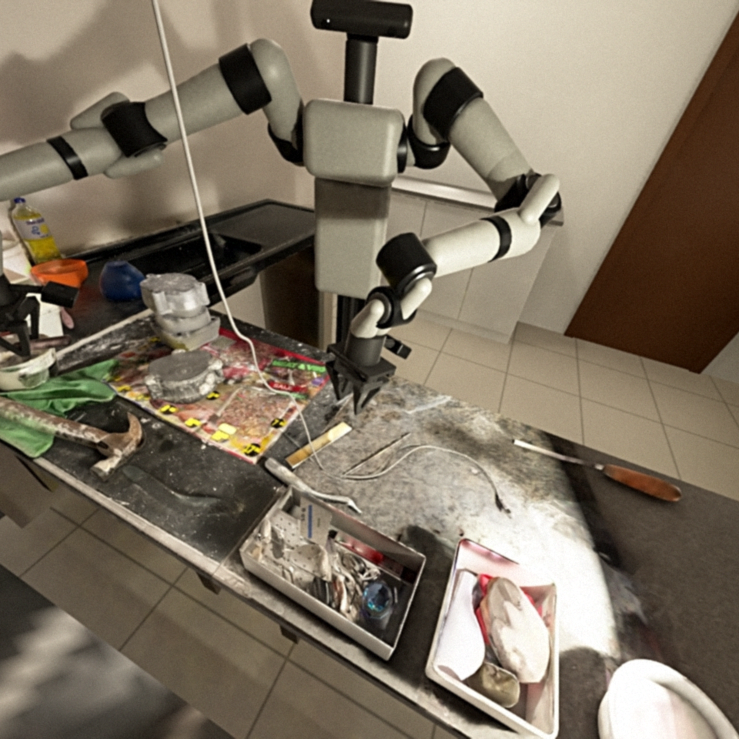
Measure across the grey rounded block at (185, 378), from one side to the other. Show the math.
Physical span ≈ 11.2 cm
Edges: (172, 351), (197, 401)
Apparent span = √((197 - 172)² + (401 - 351)²) = 56 px
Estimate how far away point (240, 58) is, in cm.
58.2
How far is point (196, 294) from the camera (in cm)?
71.9
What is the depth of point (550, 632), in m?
0.380
